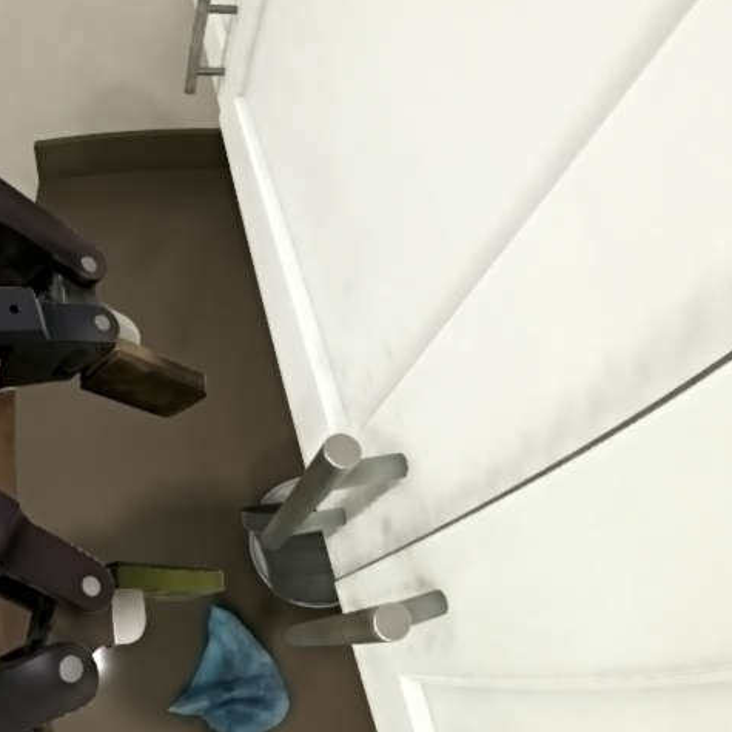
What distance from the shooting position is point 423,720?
0.18 metres

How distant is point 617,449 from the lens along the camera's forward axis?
9.5cm

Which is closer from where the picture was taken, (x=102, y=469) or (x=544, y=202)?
(x=544, y=202)

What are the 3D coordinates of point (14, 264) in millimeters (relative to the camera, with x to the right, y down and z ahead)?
(-96, -33, 111)

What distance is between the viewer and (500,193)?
0.13 metres

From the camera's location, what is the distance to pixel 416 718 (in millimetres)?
181

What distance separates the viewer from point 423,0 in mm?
151

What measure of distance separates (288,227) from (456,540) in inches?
8.88

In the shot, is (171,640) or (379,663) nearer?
(379,663)

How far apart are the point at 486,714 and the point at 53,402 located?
0.77 meters

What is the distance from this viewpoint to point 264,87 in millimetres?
333

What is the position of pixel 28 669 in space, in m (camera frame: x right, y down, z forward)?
(-0.063, 0.054, 0.063)

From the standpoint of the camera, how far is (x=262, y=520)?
1.766 ft

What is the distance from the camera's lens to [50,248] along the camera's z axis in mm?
112

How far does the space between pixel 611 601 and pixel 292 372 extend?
233mm

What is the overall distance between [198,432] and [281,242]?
51.3cm

